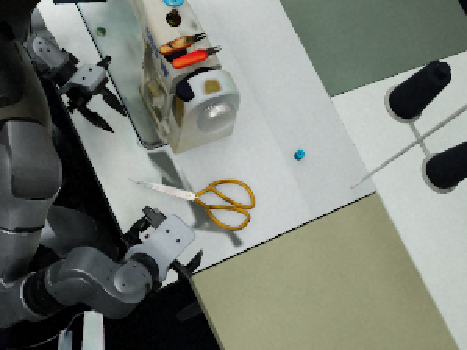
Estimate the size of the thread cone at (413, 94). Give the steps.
Actual size ~ 11.8 cm
Edge pixels: (395, 113), (445, 62)
Size in the image = sqrt((445 - 395)**2 + (113 - 62)**2) = 71 px
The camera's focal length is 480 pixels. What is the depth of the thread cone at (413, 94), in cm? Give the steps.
Distance from the camera = focal length * actual size / size in the image = 480 * 11.8 / 71 = 79.8 cm
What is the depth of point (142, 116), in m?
1.013
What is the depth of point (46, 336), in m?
1.022
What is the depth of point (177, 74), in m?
0.819
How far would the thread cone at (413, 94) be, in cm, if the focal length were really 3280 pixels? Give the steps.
Distance from the camera = focal length * actual size / size in the image = 3280 * 11.8 / 71 = 545.1 cm
